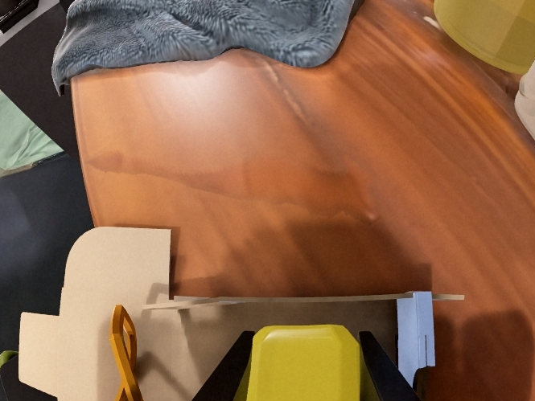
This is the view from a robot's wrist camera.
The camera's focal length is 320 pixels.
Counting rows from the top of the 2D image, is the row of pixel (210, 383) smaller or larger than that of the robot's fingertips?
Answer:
Larger.
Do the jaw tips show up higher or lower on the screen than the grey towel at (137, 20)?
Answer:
Lower.
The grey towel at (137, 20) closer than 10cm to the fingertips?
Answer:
Nope.
